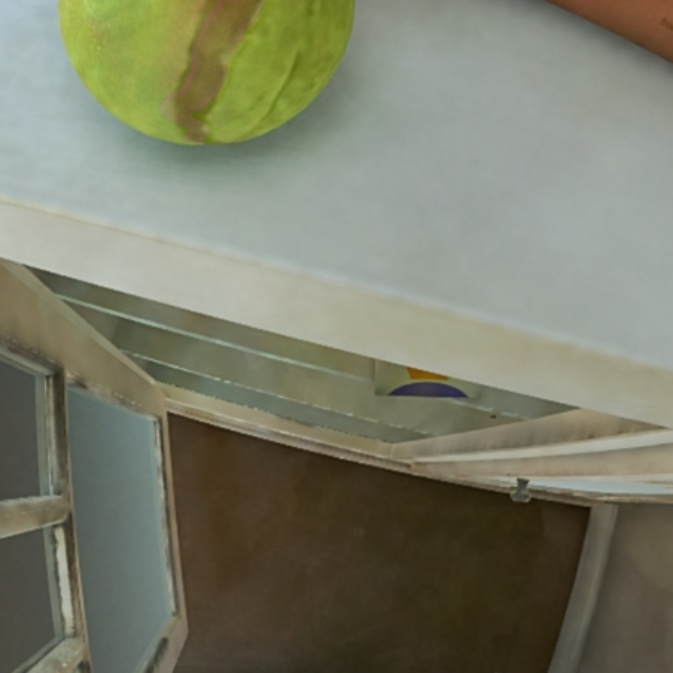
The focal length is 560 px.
**Question:** Straight-line distance, the tennis ball at (252, 0) to point (666, 201) (m)? Leave out the unit.
**Answer:** 0.131

**Question:** Estimate depth: point (468, 642). Report lengths in m. Leave out the unit.
**Answer:** 1.135

**Question:** How far would I have to move to get from point (511, 253) to point (542, 548) in a straight line (m)? Leave out the unit.
**Answer:** 1.270

**Question:** How far off is the tennis ball at (252, 0) from whoever took this picture (m)? Leave out the unit.
**Answer:** 0.079

**Question:** Tell me how far into the scene point (542, 548) sits, measured from the camera. Report lengths in m. Leave out the unit.
**Answer:** 1.203

**Question:** If I'm looking through this camera, how far away is point (666, 201) (m)? Leave out the unit.
**Answer:** 0.145

